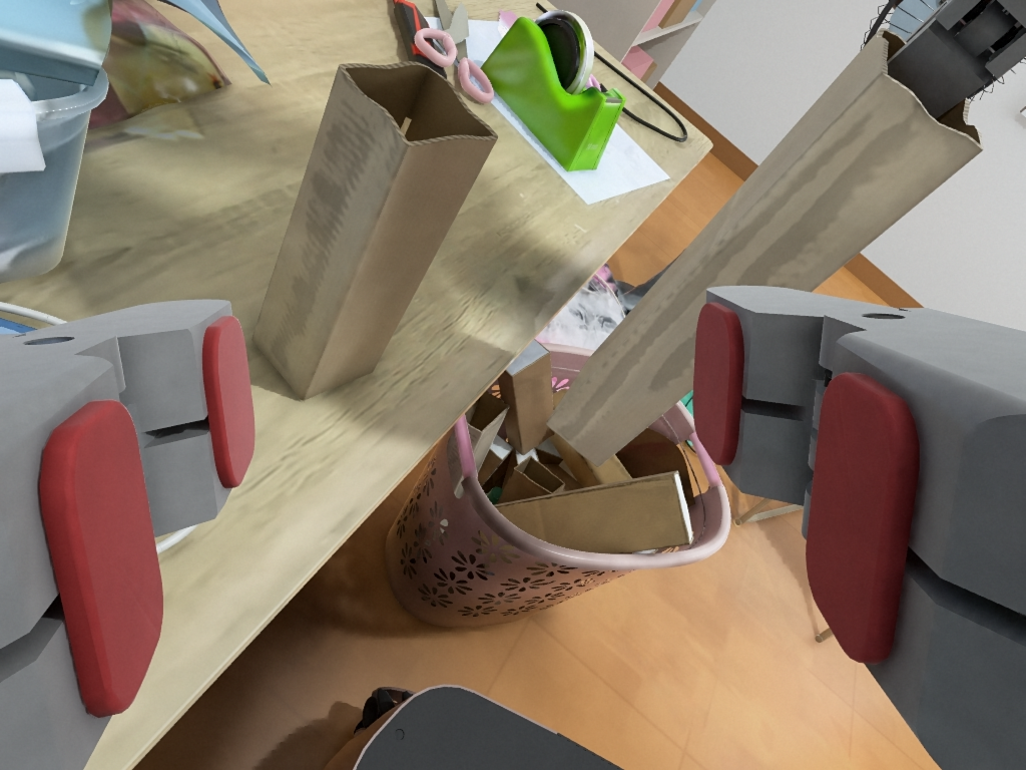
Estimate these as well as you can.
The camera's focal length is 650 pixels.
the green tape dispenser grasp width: 3.9 inches
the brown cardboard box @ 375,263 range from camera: 12.7 inches
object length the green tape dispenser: 6.4 inches
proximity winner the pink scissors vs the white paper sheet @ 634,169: the pink scissors
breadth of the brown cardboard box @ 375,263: 3.0 inches
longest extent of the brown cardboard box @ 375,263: 7.5 inches
